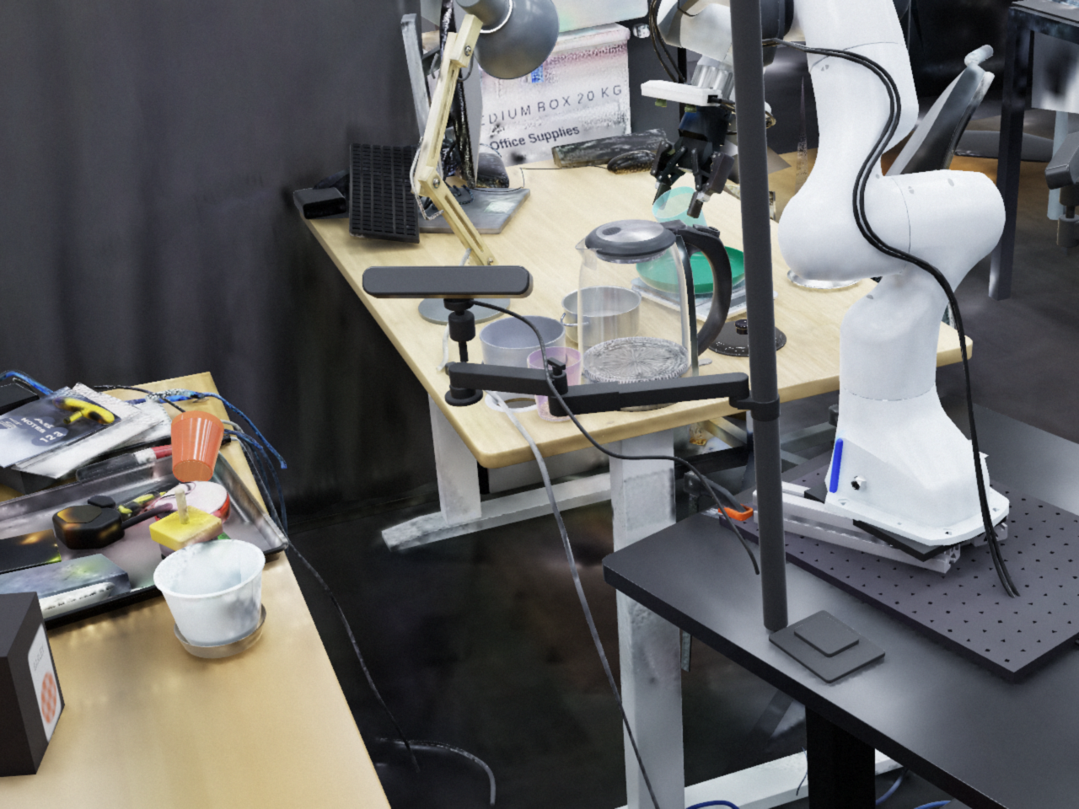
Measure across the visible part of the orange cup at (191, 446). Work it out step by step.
True span ≈ 6.6 cm
Opposite edges: (171, 446), (220, 446)
Apparent span = 220 − 171 = 49 px
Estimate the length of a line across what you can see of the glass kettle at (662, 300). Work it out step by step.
True span ≈ 21.9 cm
Opposite edges: (577, 303), (730, 298)
Apparent span = √((730 − 577)² + (303 − 298)²) = 153 px
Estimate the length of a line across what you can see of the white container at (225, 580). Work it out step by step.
True span ≈ 11.1 cm
Opposite edges: (162, 592), (261, 592)
Apparent span = 261 − 162 = 99 px
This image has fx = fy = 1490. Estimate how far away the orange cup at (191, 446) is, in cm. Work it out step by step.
Depth = focal length × true span / apparent span = 1490 × 6.6 / 49 = 200.7 cm
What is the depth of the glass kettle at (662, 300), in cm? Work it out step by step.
Depth = focal length × true span / apparent span = 1490 × 21.9 / 153 = 213.3 cm
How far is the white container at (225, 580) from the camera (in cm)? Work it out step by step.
Depth = focal length × true span / apparent span = 1490 × 11.1 / 99 = 167.1 cm
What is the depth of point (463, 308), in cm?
154.8
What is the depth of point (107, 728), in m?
1.602
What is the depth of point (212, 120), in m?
2.967
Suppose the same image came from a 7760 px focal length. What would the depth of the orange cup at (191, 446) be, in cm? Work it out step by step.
Depth = focal length × true span / apparent span = 7760 × 6.6 / 49 = 1045.2 cm
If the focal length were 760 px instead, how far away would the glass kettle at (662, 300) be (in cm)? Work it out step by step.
Depth = focal length × true span / apparent span = 760 × 21.9 / 153 = 108.8 cm
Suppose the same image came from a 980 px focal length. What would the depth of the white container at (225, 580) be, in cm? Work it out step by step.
Depth = focal length × true span / apparent span = 980 × 11.1 / 99 = 109.9 cm
